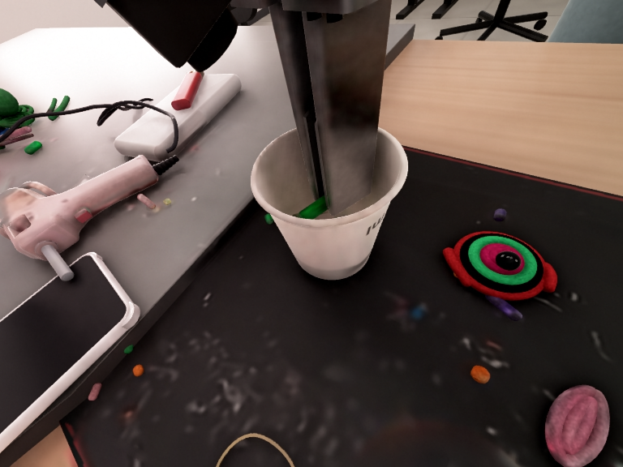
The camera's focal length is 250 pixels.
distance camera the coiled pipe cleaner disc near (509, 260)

Maybe 138 millimetres.

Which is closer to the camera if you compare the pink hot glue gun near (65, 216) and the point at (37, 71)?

The nearer one is the pink hot glue gun near (65, 216).

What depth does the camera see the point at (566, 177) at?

Roughly 189 millimetres from the viewpoint.

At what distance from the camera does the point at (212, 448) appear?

Estimated at 114 millimetres.

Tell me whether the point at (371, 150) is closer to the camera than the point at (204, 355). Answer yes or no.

Yes

